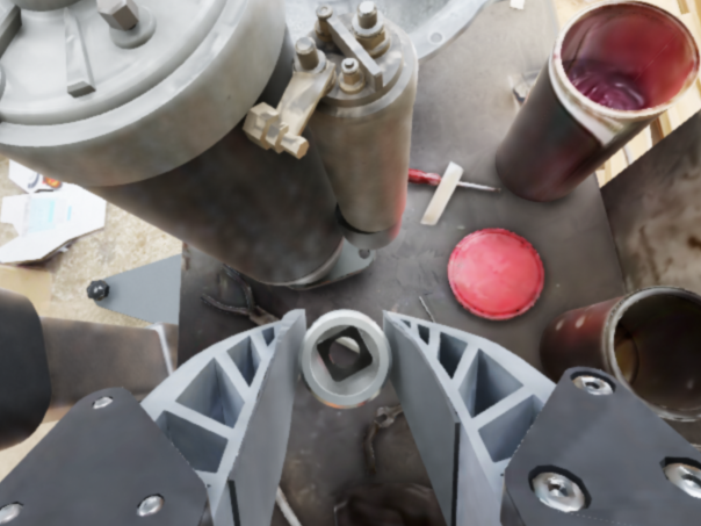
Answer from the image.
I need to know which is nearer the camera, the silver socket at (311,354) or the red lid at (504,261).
silver socket
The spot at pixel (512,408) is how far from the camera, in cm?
6.6
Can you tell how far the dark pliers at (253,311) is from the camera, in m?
0.489
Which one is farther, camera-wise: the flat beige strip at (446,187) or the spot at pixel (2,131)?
flat beige strip at (446,187)
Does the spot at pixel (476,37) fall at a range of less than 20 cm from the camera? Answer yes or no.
no
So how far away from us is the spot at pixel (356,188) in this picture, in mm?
233
